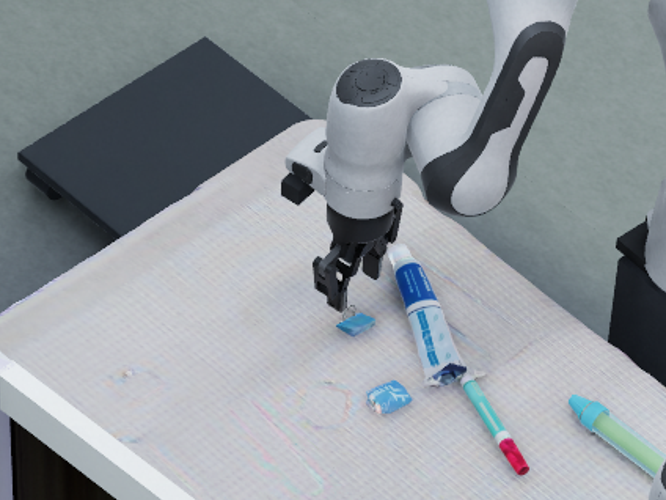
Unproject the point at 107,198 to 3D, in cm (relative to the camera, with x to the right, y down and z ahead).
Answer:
(-31.6, -7.2, 555.2)

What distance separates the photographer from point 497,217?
5651 mm

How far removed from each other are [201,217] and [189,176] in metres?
0.940

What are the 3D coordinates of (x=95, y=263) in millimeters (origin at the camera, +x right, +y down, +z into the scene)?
(-276, 16, 4594)

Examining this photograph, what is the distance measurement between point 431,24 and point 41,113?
1.999ft

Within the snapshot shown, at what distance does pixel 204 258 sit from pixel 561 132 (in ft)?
4.189

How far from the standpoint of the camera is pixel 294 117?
5.675m

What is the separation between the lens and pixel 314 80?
582.9 cm

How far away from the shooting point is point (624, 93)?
229.67 inches

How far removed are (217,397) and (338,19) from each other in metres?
1.553

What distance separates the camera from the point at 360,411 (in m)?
4.453

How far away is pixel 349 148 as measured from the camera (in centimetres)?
426.6

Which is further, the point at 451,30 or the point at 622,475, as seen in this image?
the point at 451,30

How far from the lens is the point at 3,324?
14.842 feet

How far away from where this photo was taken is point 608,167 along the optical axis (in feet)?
18.792

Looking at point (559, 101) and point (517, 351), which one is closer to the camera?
point (517, 351)

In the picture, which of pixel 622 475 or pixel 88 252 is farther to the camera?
pixel 88 252
